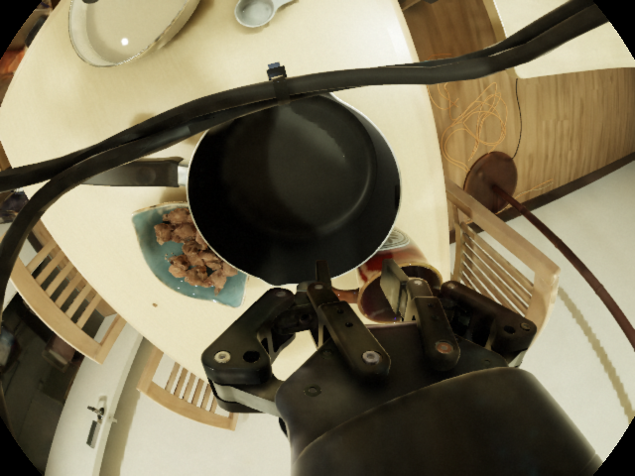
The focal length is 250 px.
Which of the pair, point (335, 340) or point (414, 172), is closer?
point (335, 340)

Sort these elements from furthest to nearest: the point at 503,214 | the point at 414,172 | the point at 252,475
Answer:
the point at 503,214 > the point at 252,475 > the point at 414,172

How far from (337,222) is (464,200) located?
424mm

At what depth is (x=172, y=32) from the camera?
0.578ft

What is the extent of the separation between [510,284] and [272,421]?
0.998 m

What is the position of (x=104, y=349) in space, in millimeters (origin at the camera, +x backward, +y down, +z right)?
(-504, 333, -635)

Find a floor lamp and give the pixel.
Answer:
(495, 184)

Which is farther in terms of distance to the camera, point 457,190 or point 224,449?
point 224,449

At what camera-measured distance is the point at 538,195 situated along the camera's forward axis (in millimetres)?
1165

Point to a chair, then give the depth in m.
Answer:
[69, 333], 0.425 m

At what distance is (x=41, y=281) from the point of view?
1.238ft

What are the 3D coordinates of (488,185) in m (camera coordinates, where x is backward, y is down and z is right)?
(-1.104, -0.278, 0.914)

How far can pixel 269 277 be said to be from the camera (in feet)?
0.944

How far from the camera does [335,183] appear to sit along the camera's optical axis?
0.308 m

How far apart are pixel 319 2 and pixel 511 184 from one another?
1.429 metres

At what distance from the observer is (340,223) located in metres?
0.337

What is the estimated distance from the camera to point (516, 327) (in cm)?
7.7

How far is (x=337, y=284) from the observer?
41.4 cm

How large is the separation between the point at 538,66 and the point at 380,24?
0.201 meters
